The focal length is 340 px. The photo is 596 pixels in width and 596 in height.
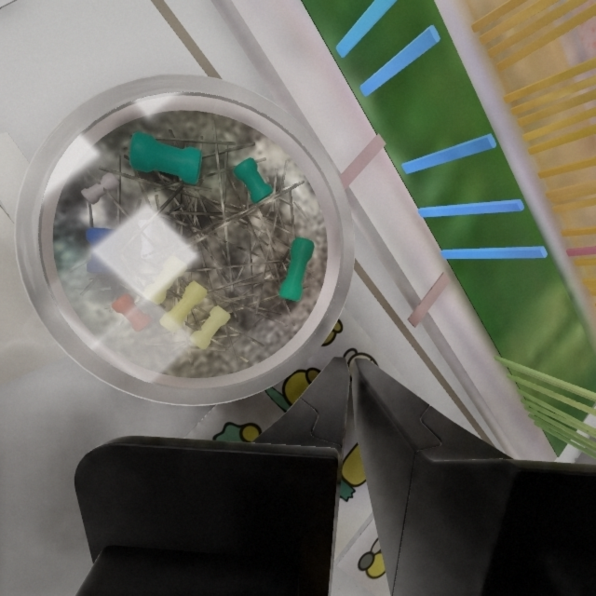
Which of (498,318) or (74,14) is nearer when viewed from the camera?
(74,14)

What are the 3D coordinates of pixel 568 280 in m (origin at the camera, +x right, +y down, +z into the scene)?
(0.112, -0.007, 0.140)

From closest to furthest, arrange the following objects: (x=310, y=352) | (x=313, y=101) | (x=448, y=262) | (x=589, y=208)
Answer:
(x=310, y=352) → (x=313, y=101) → (x=448, y=262) → (x=589, y=208)

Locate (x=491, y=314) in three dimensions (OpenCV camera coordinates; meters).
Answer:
(0.072, 0.006, 0.125)

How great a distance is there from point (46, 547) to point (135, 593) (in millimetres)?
80

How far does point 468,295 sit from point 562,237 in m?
0.054

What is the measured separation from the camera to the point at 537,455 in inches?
5.68

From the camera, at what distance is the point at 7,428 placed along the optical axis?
8.2cm

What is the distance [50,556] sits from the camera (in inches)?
3.48

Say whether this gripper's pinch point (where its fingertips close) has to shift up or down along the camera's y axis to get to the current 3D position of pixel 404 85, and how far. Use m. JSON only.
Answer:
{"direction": "up", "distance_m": 0.089}

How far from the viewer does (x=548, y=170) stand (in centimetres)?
12.4

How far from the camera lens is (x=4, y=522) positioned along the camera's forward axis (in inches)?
3.30

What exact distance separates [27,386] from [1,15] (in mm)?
85

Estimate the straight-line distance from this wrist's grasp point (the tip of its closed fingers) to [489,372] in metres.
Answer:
0.060

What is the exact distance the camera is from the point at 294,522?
0.121ft

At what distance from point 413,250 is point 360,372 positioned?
0.045 metres

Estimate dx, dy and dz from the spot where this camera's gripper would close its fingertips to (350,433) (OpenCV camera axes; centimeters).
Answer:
(0.2, 2.2, 0.7)

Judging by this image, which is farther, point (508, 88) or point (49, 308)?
point (508, 88)

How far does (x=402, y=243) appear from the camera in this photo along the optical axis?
10.8cm

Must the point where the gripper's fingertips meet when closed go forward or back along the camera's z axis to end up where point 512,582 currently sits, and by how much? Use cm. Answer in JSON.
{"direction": "back", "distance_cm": 7.1}

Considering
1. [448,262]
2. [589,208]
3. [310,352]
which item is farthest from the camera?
[589,208]

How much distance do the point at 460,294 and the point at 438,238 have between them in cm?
2.2

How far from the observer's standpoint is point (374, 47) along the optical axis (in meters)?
0.097

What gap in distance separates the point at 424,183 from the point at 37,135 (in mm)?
106

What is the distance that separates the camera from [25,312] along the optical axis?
77 mm

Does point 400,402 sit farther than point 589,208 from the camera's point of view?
No

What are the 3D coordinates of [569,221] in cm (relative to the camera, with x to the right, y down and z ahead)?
(11.0, -3.1, 13.6)
